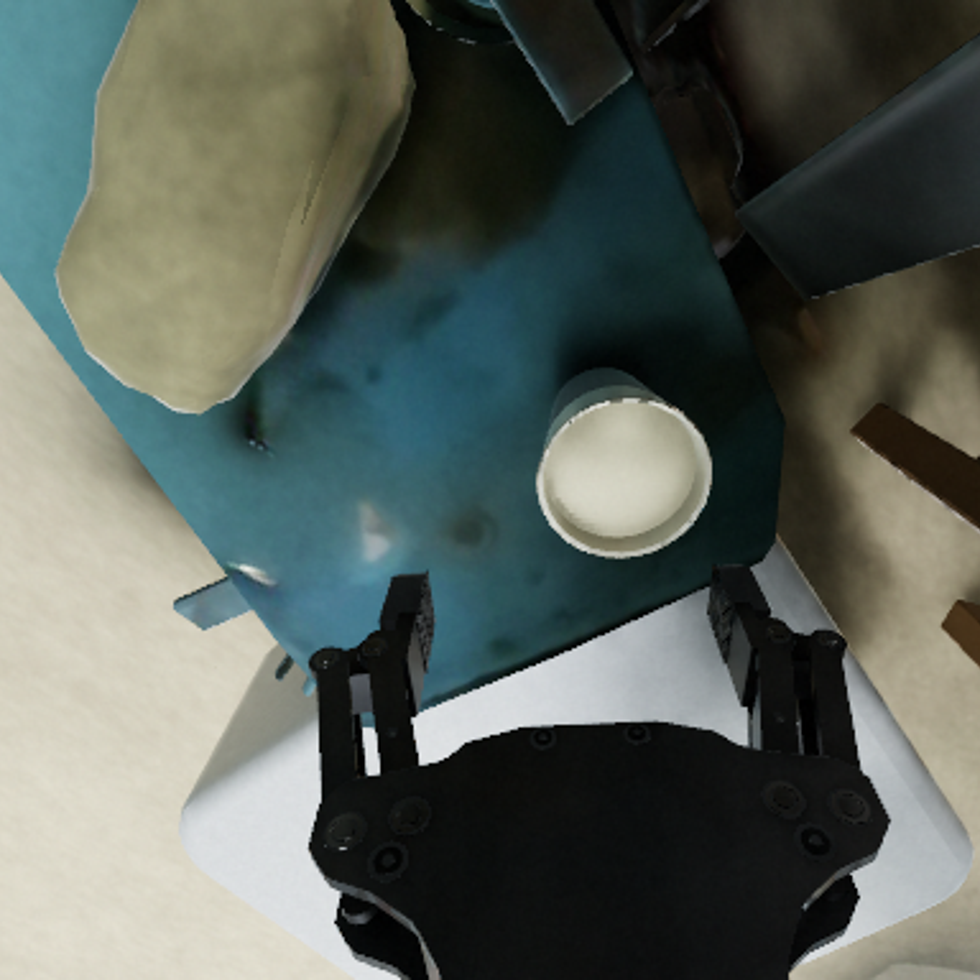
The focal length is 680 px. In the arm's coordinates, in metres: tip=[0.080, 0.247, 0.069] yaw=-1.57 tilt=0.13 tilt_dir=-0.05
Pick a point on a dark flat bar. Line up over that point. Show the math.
Dark flat bar: pixel (575, 62)
Going straight down, the gripper lands at: (555, 466)
Gap right in the image ≈ 0.009 m
Gap up in the image ≈ 0.130 m
Image right, in the arm's axes = (cos(yaw), sin(yaw)) = (cos(-1.57), sin(-1.57)) = (0.001, -1.000)
Image up, in the arm's axes = (-sin(yaw), cos(yaw)) = (1.000, 0.001)
Move = gap right * image right + gap up * image up = 0.009 * (0.001, -1.000) + 0.130 * (1.000, 0.001) = (0.130, -0.009) m
Target = tip + move = (0.080, 0.247) + (0.130, -0.009) = (0.210, 0.238) m
Distance to move = sqrt(0.130^2 + (-0.009)^2) = 0.130 m
Lined up before the move (within 0.02 m)? 0.130 >= 0.02, so no
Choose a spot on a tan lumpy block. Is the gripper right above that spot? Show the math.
Tan lumpy block: pixel (261, 103)
Going straight down, the gripper lands at: (555, 466)
Gap right in the image ≈ -0.081 m
Gap up in the image ≈ 0.115 m
Image right, in the arm's axes = (cos(yaw), sin(yaw)) = (cos(-1.57), sin(-1.57)) = (0.001, -1.000)
Image up, in the arm's axes = (-sin(yaw), cos(yaw)) = (1.000, 0.001)
Move = gap right * image right + gap up * image up = -0.081 * (0.001, -1.000) + 0.115 * (1.000, 0.001) = (0.115, 0.081) m
Target = tip + move = (0.080, 0.247) + (0.115, 0.081) = (0.195, 0.328) m
Distance to move = sqrt(0.115^2 + 0.081^2) = 0.141 m
Lined up (within 0.02 m)? 0.141 >= 0.02, so no
